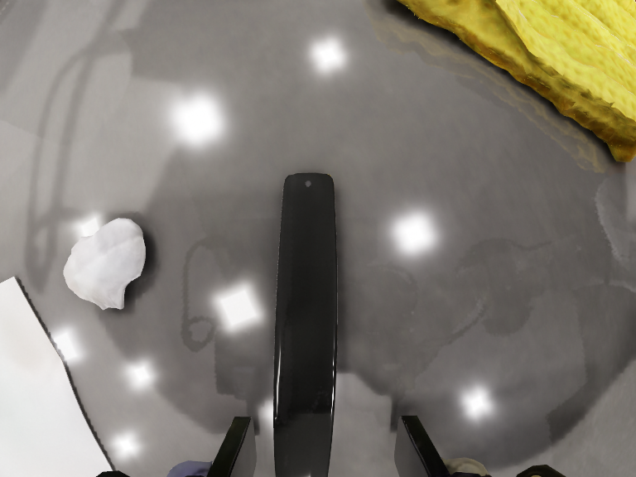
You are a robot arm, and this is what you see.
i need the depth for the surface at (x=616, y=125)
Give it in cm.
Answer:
About 10.8 centimetres
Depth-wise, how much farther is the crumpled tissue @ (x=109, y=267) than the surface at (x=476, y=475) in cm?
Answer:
About 4.0 centimetres
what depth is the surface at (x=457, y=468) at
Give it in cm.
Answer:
About 7.1 centimetres
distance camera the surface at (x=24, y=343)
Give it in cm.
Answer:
About 10.9 centimetres
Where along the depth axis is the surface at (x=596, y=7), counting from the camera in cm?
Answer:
About 10.5 centimetres
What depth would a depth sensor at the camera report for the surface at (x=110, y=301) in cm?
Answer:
About 10.3 centimetres
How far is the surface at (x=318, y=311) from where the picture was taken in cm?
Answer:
About 10.7 centimetres
